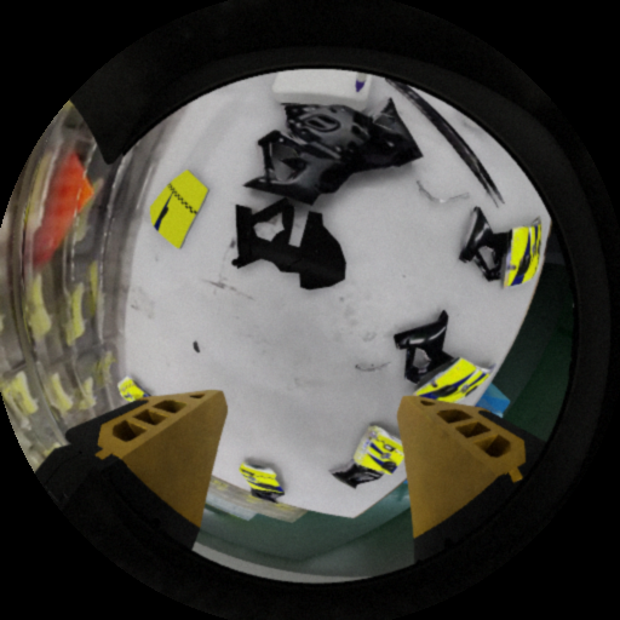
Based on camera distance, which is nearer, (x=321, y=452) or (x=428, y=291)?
(x=428, y=291)

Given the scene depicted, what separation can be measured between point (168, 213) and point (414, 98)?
20.2 centimetres

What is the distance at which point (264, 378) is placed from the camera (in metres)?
0.16

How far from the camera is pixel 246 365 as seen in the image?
159mm

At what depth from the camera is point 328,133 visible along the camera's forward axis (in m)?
0.10

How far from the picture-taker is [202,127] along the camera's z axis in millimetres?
118

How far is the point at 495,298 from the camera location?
12.8cm

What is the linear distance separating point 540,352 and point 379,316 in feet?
5.39

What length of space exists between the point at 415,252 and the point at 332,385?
110mm

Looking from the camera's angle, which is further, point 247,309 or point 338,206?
point 247,309

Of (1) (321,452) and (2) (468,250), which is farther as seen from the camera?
(1) (321,452)

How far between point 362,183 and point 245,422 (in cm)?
20.8

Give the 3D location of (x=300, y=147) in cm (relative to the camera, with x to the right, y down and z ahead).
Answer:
(-0.5, -9.3, 10.3)

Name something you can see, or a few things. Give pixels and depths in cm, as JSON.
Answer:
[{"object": "curved panel", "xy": [443, 385], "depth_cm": 13.3}, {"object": "yellow decal panel", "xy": [187, 190], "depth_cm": 12.5}]

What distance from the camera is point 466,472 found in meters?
0.04

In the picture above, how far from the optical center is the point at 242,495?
0.42 meters

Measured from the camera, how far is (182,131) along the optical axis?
4.67 inches

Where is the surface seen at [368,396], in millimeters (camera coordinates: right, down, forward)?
(45, 66, 155)
